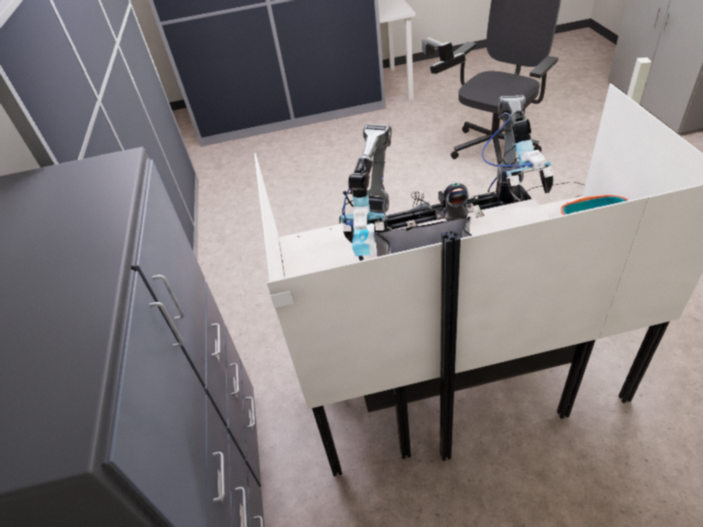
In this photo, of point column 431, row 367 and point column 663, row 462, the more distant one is point column 663, row 462.
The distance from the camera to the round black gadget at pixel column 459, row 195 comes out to 212 cm.
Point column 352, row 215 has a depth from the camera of 197 cm.
